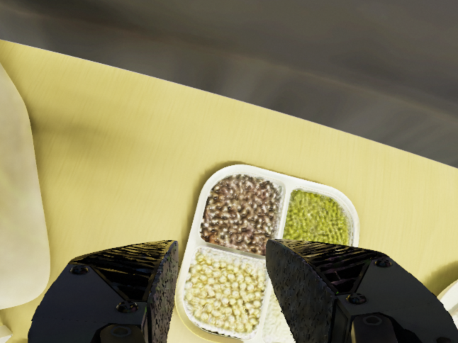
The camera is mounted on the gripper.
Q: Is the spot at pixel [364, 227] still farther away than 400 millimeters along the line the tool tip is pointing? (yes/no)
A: No.
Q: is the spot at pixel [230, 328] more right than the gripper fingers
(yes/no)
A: Yes.
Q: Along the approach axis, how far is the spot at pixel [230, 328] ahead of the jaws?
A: About 158 millimeters.
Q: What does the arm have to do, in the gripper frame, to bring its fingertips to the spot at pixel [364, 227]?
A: Right: 170 millimeters; down: 65 millimeters; forward: 227 millimeters.
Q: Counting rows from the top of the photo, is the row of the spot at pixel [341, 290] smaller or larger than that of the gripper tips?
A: Larger.
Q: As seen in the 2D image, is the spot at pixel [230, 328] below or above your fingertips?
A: Below.
